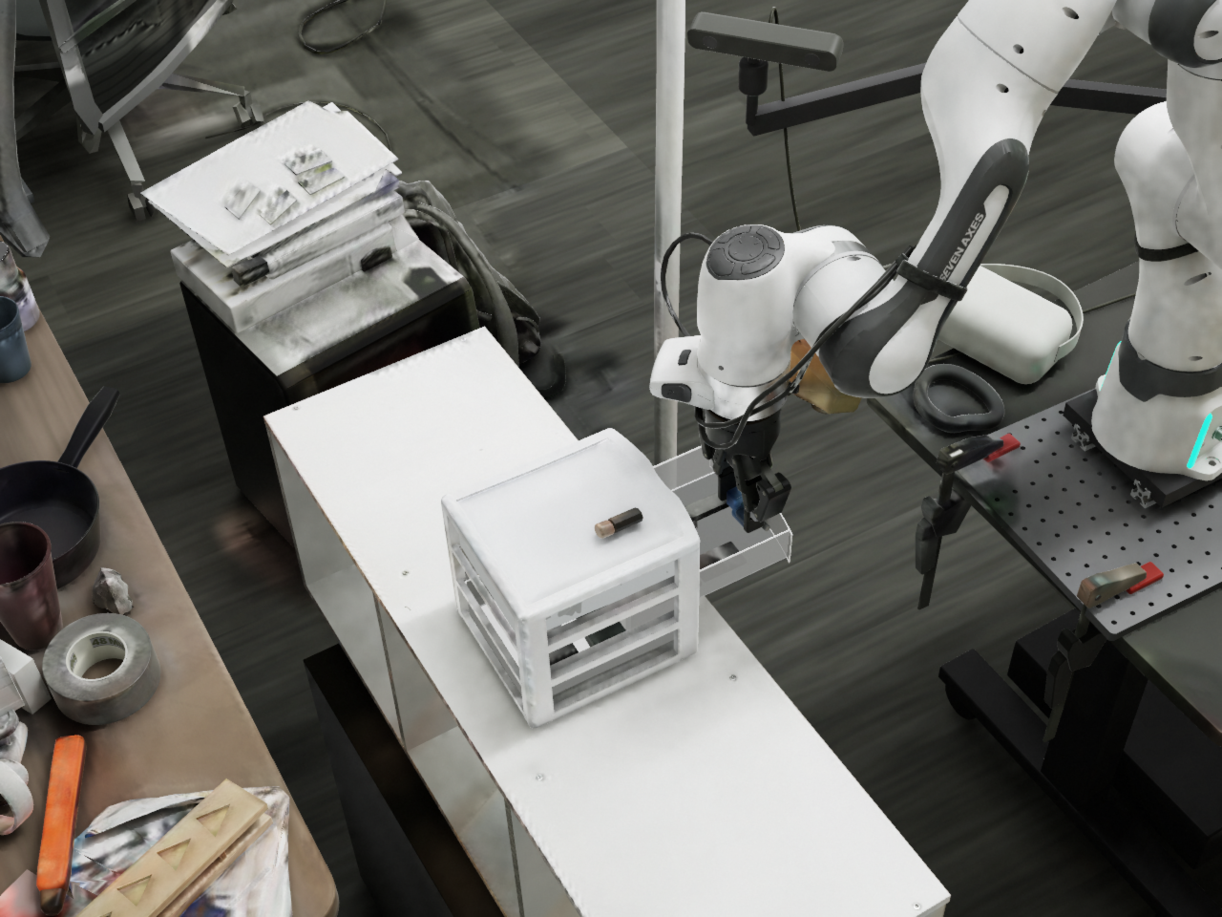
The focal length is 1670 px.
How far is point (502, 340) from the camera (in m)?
3.164
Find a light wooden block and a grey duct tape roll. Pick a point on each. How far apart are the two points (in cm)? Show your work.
Light wooden block: pixel (170, 869), depth: about 159.8 cm
Grey duct tape roll: pixel (67, 692), depth: about 174.1 cm
Gap in the image plane: about 20.8 cm
Depth gap = 174.1 - 159.8 = 14.3 cm
Total distance = sqrt(gap in the image plane^2 + depth gap^2) = sqrt(20.8^2 + 14.3^2) = 25.2 cm
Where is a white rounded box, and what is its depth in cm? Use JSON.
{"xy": [987, 314], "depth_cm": 203.3}
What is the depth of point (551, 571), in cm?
157.9
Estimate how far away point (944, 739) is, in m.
2.637
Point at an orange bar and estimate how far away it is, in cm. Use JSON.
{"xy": [62, 797], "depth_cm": 167.9}
